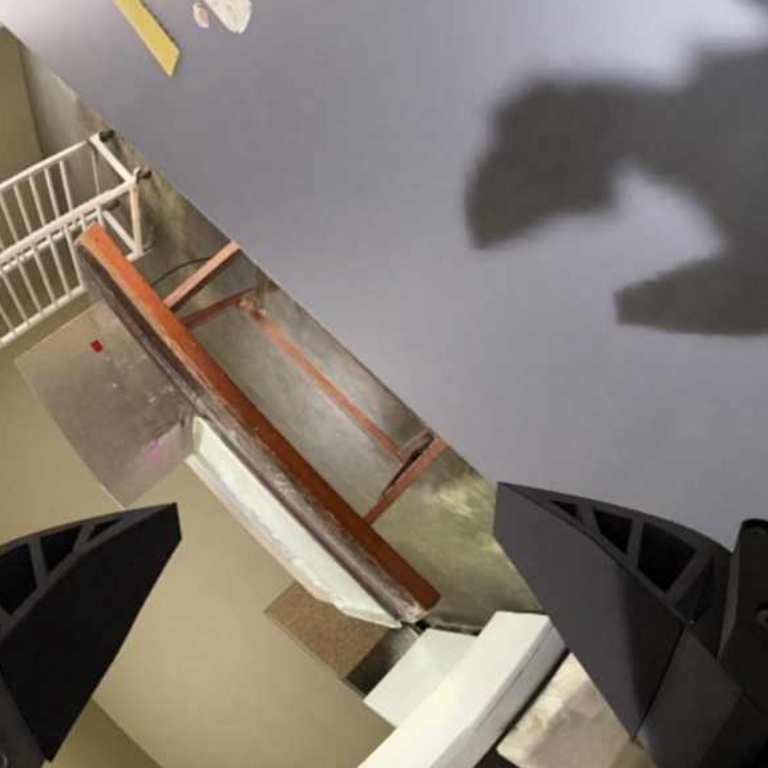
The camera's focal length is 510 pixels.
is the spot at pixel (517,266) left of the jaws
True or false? false
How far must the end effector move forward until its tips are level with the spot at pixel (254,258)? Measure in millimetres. approximately 249 millimetres
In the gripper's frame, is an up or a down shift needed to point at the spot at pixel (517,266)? up
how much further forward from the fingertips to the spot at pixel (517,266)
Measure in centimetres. approximately 9.3 centimetres
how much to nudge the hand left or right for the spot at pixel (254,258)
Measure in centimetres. 5.1 centimetres to the left
